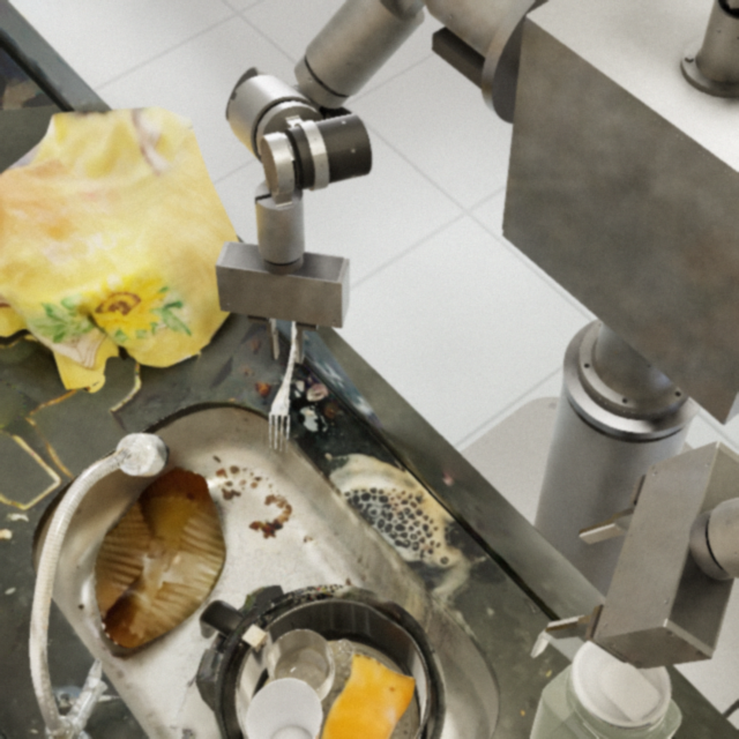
In the real scene, the orange sponge near (x=375, y=692) and the steel fork near (x=283, y=394) are separated by 0.37 m, point to point.
The steel fork near (x=283, y=394) and the silver flexible tap hose near (x=136, y=453) differ in depth, and the closer of them is the silver flexible tap hose.
From the camera, the spot at pixel (x=420, y=617) is more distant than the spot at pixel (x=480, y=40) by 0.25 m.
